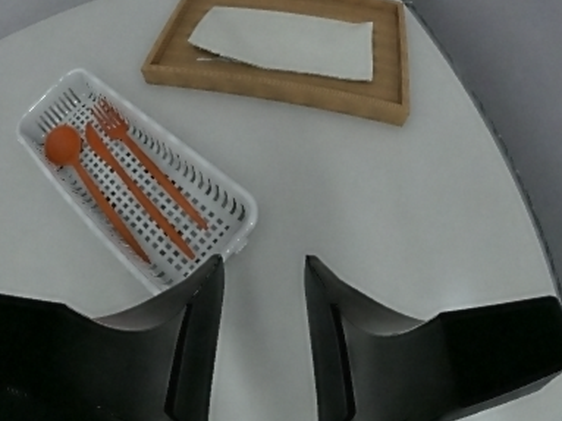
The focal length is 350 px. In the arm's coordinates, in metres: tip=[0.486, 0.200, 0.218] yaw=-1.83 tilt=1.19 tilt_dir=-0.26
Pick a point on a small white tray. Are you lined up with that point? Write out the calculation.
Small white tray: pixel (85, 79)
Where the gripper would land if it went straight down: (265, 290)
Gap right in the image ~ -0.196 m
Gap up in the image ~ 0.207 m
Image right, in the arm's axes = (cos(yaw), sin(yaw)) = (cos(-1.83), sin(-1.83)) = (-0.256, -0.967)
Image up, in the arm's axes = (-sin(yaw), cos(yaw)) = (0.967, -0.256)
Move = gap right * image right + gap up * image up = -0.196 * (-0.256, -0.967) + 0.207 * (0.967, -0.256) = (0.250, 0.137) m
Target = tip + move = (0.486, 0.200) + (0.250, 0.137) = (0.736, 0.337) m
Distance to move = sqrt(0.250**2 + 0.137**2) = 0.285 m
Lined up (within 0.02 m)? 0.285 >= 0.02, so no
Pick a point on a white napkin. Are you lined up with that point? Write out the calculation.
White napkin: pixel (347, 53)
Where the gripper would land if it went straight down: (265, 290)
Gap right in the image ~ 0.089 m
Gap up in the image ~ 0.248 m
Image right, in the arm's axes = (cos(yaw), sin(yaw)) = (cos(-1.83), sin(-1.83)) = (-0.256, -0.967)
Image up, in the arm's axes = (-sin(yaw), cos(yaw)) = (0.967, -0.256)
Move = gap right * image right + gap up * image up = 0.089 * (-0.256, -0.967) + 0.248 * (0.967, -0.256) = (0.217, -0.150) m
Target = tip + move = (0.486, 0.200) + (0.217, -0.150) = (0.703, 0.050) m
Distance to move = sqrt(0.217**2 + (-0.150)**2) = 0.264 m
Lined up (within 0.02 m)? 0.264 >= 0.02, so no
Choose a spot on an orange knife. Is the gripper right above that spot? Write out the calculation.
Orange knife: pixel (99, 145)
Where the gripper would land if it went straight down: (265, 290)
Gap right in the image ~ -0.169 m
Gap up in the image ~ 0.134 m
Image right, in the arm's axes = (cos(yaw), sin(yaw)) = (cos(-1.83), sin(-1.83)) = (-0.256, -0.967)
Image up, in the arm's axes = (-sin(yaw), cos(yaw)) = (0.967, -0.256)
Move = gap right * image right + gap up * image up = -0.169 * (-0.256, -0.967) + 0.134 * (0.967, -0.256) = (0.173, 0.129) m
Target = tip + move = (0.486, 0.200) + (0.173, 0.129) = (0.659, 0.329) m
Distance to move = sqrt(0.173**2 + 0.129**2) = 0.216 m
Lined up (within 0.02 m)? 0.216 >= 0.02, so no
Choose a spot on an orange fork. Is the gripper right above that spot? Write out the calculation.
Orange fork: pixel (119, 129)
Where the gripper would land if it went straight down: (265, 290)
Gap right in the image ~ -0.149 m
Gap up in the image ~ 0.152 m
Image right, in the arm's axes = (cos(yaw), sin(yaw)) = (cos(-1.83), sin(-1.83)) = (-0.256, -0.967)
Image up, in the arm's axes = (-sin(yaw), cos(yaw)) = (0.967, -0.256)
Move = gap right * image right + gap up * image up = -0.149 * (-0.256, -0.967) + 0.152 * (0.967, -0.256) = (0.185, 0.105) m
Target = tip + move = (0.486, 0.200) + (0.185, 0.105) = (0.671, 0.305) m
Distance to move = sqrt(0.185**2 + 0.105**2) = 0.213 m
Lined up (within 0.02 m)? 0.213 >= 0.02, so no
